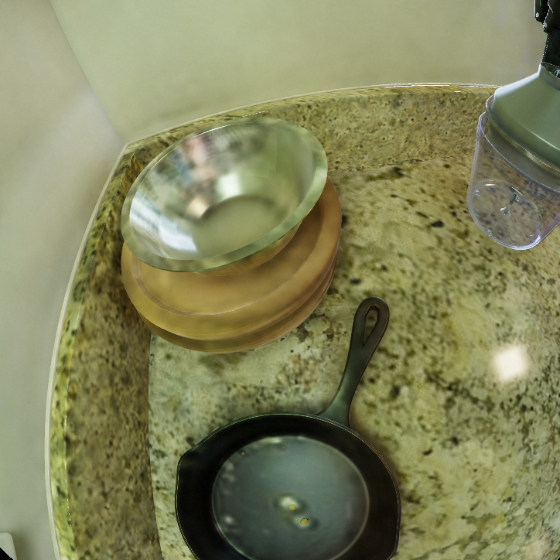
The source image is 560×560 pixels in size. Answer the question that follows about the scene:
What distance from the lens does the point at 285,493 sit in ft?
0.57

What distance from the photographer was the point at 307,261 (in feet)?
0.60

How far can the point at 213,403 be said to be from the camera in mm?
224

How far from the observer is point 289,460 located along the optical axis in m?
0.19

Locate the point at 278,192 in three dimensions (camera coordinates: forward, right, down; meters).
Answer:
(0.212, -0.001, -0.068)

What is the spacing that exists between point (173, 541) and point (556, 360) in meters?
0.38

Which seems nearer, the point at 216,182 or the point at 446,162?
the point at 216,182

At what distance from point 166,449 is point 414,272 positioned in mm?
279

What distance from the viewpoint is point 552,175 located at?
0.13 metres

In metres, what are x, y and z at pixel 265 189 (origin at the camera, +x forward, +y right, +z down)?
(0.219, -0.012, -0.073)

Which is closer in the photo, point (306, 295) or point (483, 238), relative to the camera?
point (306, 295)

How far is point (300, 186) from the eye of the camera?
7.51 inches

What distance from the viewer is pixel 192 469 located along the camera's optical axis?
17.7cm

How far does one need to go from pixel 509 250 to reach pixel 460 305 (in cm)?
9.8

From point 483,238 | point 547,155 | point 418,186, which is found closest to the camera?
point 547,155

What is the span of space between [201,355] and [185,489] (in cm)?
12.1

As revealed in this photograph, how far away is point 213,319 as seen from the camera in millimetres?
175

